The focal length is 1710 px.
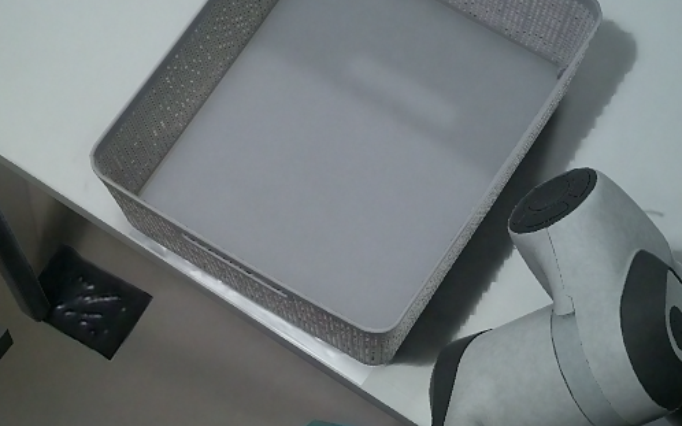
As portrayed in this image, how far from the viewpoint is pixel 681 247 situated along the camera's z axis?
4.701 feet

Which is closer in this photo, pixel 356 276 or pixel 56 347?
pixel 356 276

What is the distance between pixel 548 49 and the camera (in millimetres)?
1474

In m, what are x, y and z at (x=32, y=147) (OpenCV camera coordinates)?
(-0.264, -0.056, 1.460)

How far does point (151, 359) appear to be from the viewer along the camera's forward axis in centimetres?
217.8

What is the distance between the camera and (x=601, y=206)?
113.1cm

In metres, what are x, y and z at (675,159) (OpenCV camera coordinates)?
(0.285, -0.045, 1.462)

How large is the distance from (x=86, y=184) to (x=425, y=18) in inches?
12.94

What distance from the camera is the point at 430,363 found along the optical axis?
1393 millimetres

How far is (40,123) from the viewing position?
57.79 inches

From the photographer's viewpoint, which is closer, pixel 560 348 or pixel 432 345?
pixel 560 348

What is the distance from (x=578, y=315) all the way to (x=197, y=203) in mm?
441

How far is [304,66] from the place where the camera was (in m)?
1.486

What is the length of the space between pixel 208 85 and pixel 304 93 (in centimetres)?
8.3

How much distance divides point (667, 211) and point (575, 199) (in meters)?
0.334

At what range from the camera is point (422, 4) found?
150.9cm

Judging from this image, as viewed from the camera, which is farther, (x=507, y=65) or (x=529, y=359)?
(x=507, y=65)
